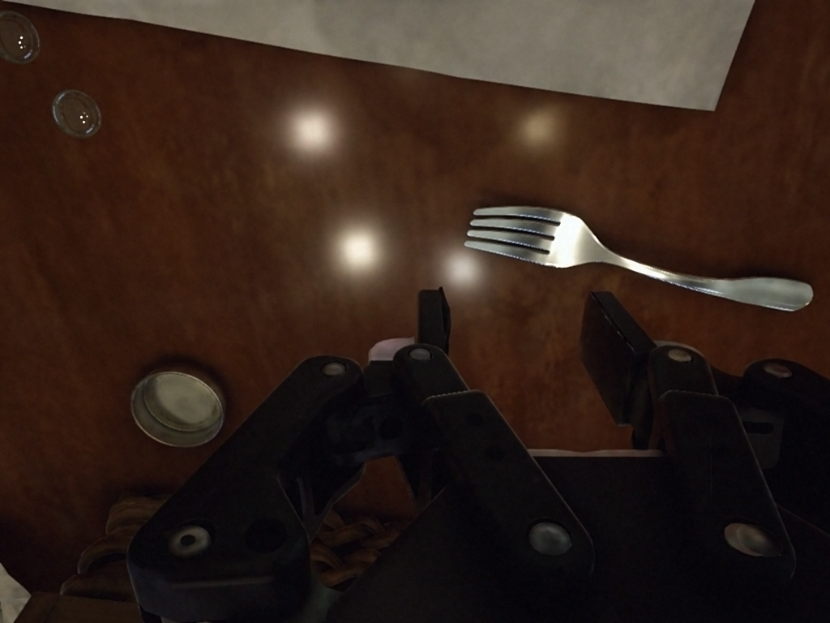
1. I need to line up with the clear glass gem located at [78, 117]. How far sideways?
A) right 0.157 metres B) left 0.157 metres
B
2. Please say if the small round container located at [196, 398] is on the left or right of the tool.
A) right B) left
B
3. Do you know how far the fingertips are from the silver fork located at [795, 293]?
A) 0.172 metres B) 0.107 metres C) 0.066 metres
A
4. Figure out the three-component gripper-frame offset to the point at [526, 182].
A) right 0.019 metres, down 0.021 metres and forward 0.088 metres B) right 0.019 metres, up 0.021 metres and forward 0.088 metres
B
5. In the end effector's frame, what displacement reaches the point at [713, 204]?
A) right 0.101 metres, up 0.011 metres and forward 0.089 metres B) left 0.101 metres, up 0.011 metres and forward 0.089 metres
A
6. right of the claw: the point at [137, 290]?
A) No B) Yes
A
